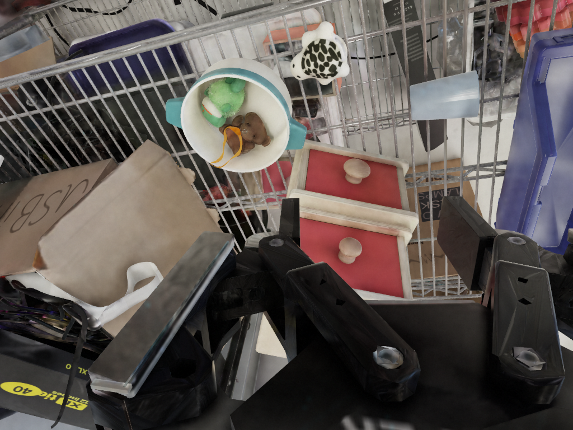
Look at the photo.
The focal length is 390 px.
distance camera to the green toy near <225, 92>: 45 cm
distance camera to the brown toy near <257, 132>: 48 cm
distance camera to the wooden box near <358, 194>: 46 cm
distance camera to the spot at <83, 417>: 61 cm
